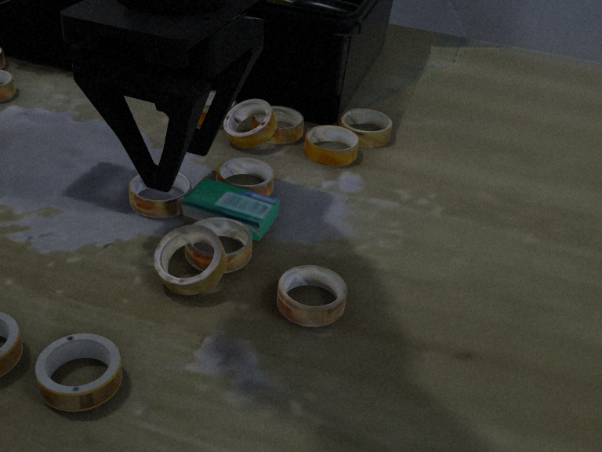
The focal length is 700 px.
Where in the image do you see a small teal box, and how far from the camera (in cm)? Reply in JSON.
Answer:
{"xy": [226, 201], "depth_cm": 40.9}

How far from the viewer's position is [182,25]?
321mm

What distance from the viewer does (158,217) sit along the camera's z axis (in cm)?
41.1

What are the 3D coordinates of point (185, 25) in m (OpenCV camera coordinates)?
(-0.053, -0.092, 0.321)

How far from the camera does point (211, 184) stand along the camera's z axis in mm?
422

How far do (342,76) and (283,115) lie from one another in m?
0.053

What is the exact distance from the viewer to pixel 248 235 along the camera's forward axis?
1.265 feet

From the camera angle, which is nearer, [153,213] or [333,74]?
[153,213]

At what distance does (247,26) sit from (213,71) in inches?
1.90

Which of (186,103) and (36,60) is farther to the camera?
(36,60)

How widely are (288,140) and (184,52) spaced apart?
190 millimetres

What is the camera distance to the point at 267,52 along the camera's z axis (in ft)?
1.643

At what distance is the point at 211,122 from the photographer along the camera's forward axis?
0.412 m

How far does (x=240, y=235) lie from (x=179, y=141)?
6.8 centimetres

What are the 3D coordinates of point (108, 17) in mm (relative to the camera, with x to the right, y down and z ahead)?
(-88, -95, 322)

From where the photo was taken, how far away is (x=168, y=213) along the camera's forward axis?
411 millimetres

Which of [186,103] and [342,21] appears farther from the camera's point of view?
[342,21]

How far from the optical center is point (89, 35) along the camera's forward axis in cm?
32.1
